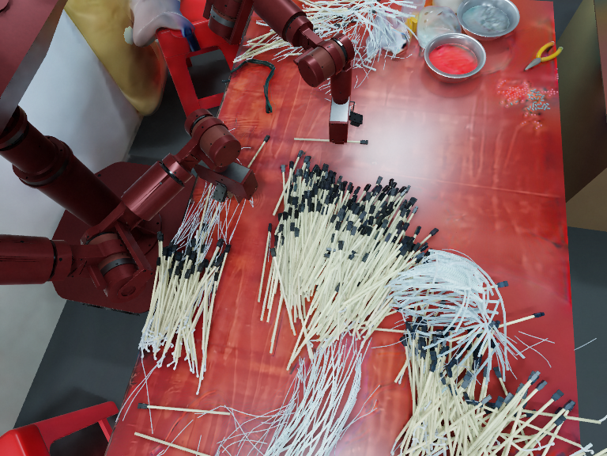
So how far away from us is the silver bowl @ (450, 51) in this picture?
About 114cm
Given the surface at (553, 330) and the surface at (216, 72), return the one farther from the camera.
The surface at (216, 72)
How far is the surface at (404, 438) beyond the surface at (19, 20) as seen from the camera?
About 18cm
From this vantage point, how far off is the surface at (331, 264)?
About 89cm
